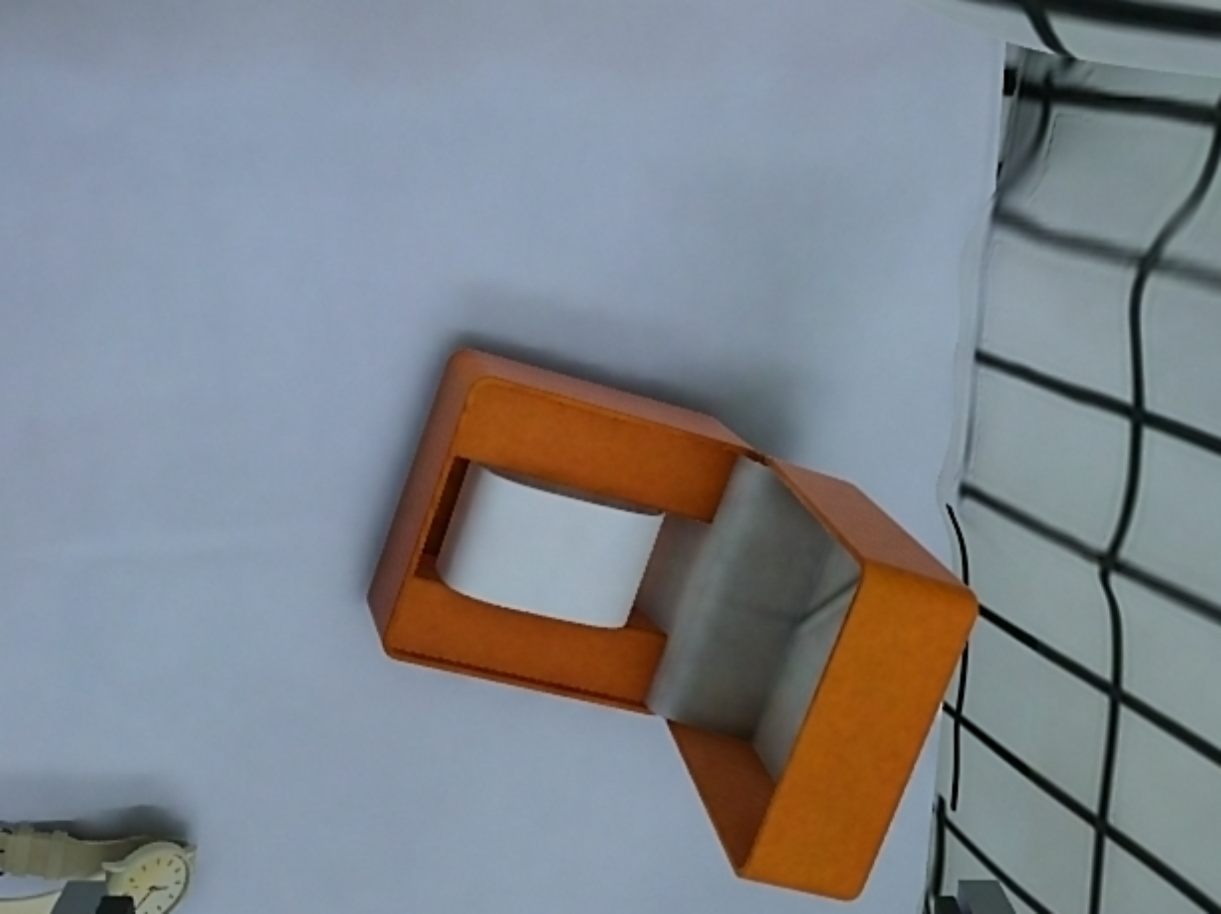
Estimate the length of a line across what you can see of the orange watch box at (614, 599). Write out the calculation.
Physical size ≈ 18.6 cm
Opposite edges: (396, 508), (928, 732)
Size in the image = √((928 - 396)² + (732 - 508)²) = 577 px
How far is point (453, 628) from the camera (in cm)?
52.1
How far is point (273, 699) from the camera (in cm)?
55.1
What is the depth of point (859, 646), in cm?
43.2
